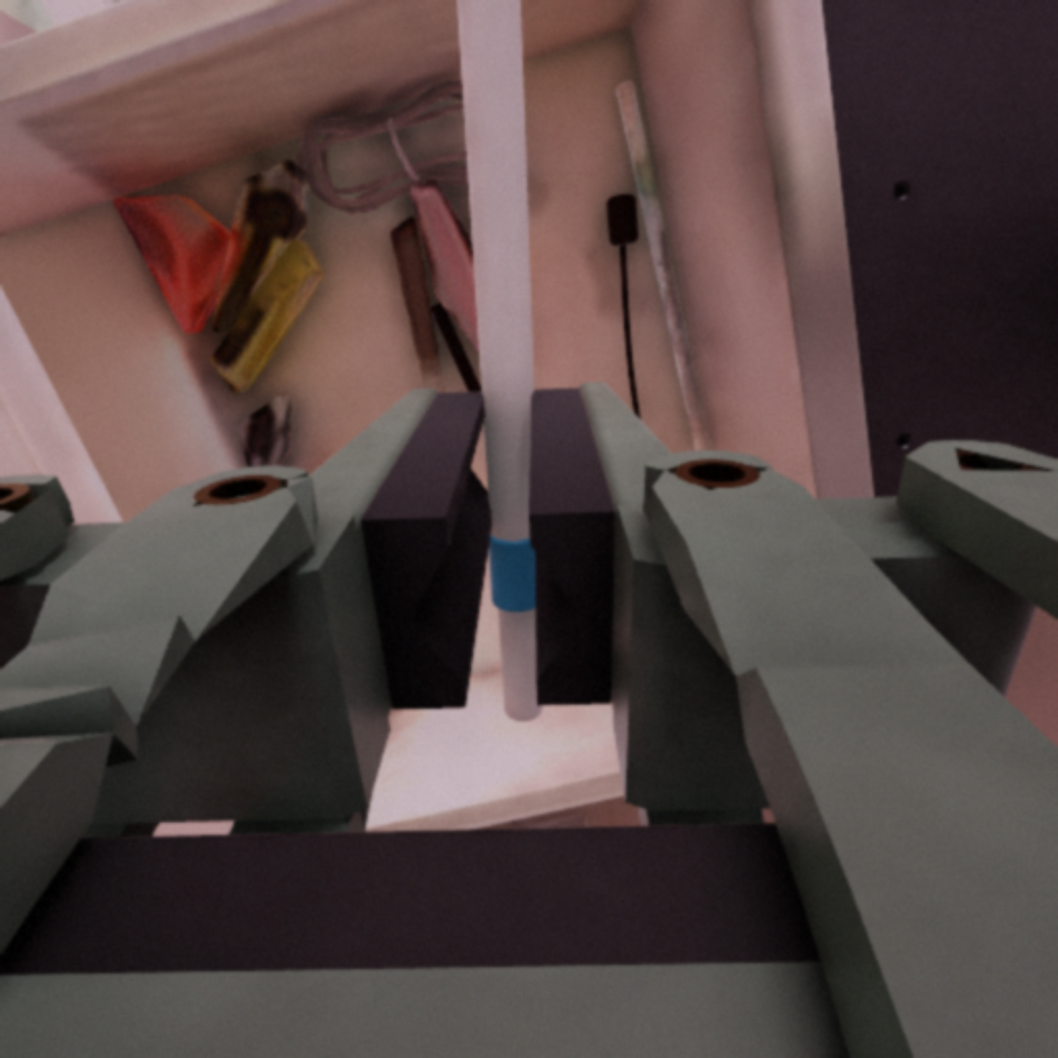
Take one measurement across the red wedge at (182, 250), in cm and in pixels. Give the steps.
Real size ≈ 3.6 cm
Edge pixels: (149, 269), (226, 227)
Size in pixels = √((226 − 149)² + (269 − 227)²) = 88 px
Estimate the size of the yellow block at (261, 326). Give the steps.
Real size ≈ 6.5 cm
Edge pixels: (224, 380), (313, 252)
Size in pixels = √((313 − 224)² + (380 − 252)²) = 156 px
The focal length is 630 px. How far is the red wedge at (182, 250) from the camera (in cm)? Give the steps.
Distance from the camera = focal length × real size / size in pixels = 630 × 3.6 / 88 = 25.8 cm
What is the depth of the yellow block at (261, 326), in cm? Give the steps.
Distance from the camera = focal length × real size / size in pixels = 630 × 6.5 / 156 = 26.2 cm
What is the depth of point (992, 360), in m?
0.49
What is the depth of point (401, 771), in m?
0.27
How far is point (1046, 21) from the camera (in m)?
0.42
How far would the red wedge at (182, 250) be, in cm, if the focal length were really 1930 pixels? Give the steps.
Distance from the camera = focal length × real size / size in pixels = 1930 × 3.6 / 88 = 79.0 cm
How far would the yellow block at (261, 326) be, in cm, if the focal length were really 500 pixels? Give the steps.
Distance from the camera = focal length × real size / size in pixels = 500 × 6.5 / 156 = 20.8 cm
